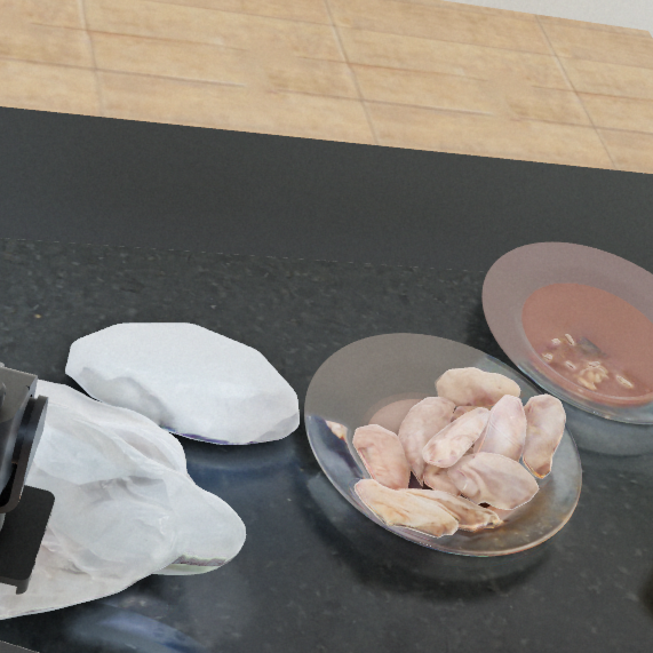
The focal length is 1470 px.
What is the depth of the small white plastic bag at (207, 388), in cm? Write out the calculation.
Physical size ≈ 17.9 cm
Endpoints: (82, 337), (298, 426)
Size in pixels = √((298 - 82)² + (426 - 337)²) = 234 px
Distance from the camera = focal length × physical size / size in pixels = 1470 × 17.9 / 234 = 112.4 cm
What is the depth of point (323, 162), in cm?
144.1
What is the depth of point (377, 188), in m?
1.44
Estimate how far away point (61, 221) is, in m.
1.26
